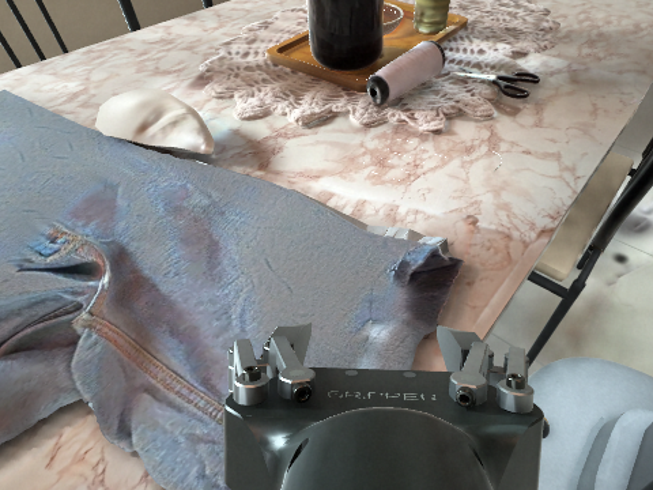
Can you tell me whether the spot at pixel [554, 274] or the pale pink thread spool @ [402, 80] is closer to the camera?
The pale pink thread spool @ [402, 80].
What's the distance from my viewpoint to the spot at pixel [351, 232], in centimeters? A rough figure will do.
38 cm.
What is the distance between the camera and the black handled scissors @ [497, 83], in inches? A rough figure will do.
22 in.
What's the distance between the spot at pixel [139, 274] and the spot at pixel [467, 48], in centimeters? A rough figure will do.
62 cm.
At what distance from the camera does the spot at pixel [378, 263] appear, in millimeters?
356 mm.
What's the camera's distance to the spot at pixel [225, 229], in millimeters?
398 mm.
